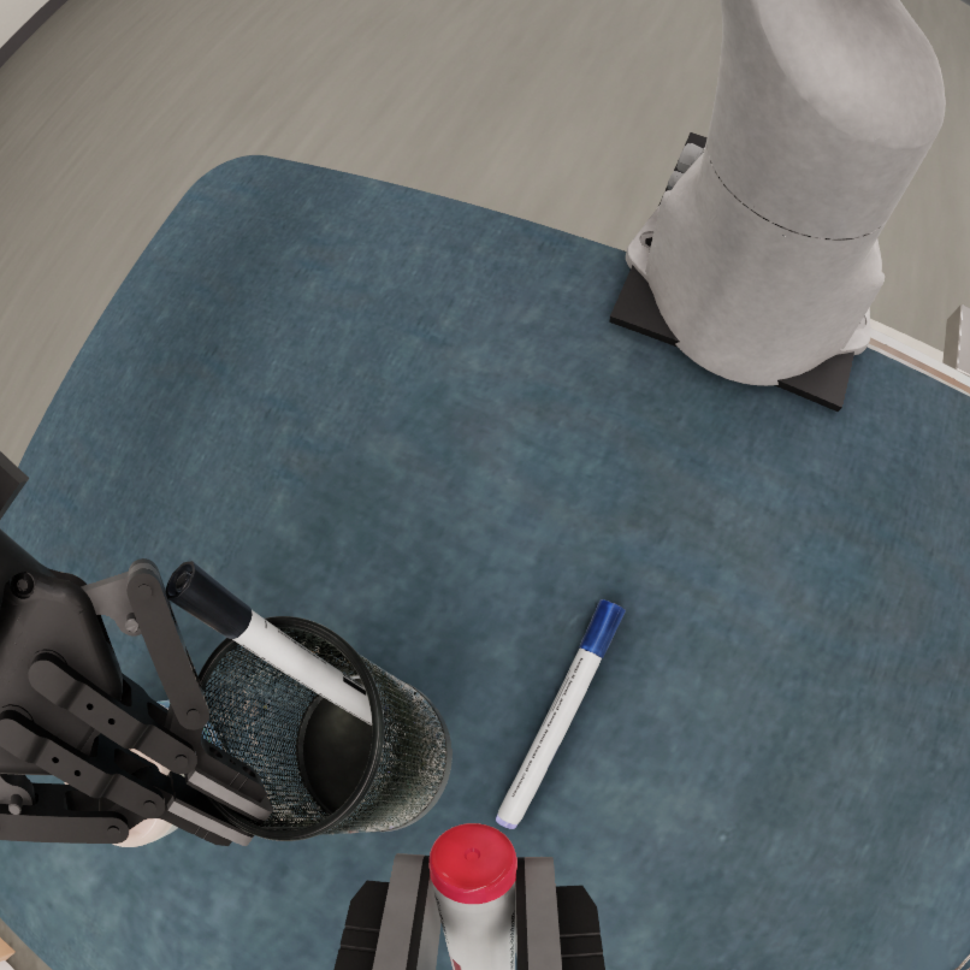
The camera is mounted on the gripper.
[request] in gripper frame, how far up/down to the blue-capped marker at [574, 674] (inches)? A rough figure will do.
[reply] down 4 inches
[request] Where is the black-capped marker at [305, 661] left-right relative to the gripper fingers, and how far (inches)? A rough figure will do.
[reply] left 3 inches
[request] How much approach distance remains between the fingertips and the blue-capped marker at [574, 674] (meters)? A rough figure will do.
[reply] 0.23 meters
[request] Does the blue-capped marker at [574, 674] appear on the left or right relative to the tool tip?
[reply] right
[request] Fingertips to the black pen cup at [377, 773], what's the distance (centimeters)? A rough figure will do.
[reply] 13 centimeters
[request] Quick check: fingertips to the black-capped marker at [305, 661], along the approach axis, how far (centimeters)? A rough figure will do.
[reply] 14 centimeters
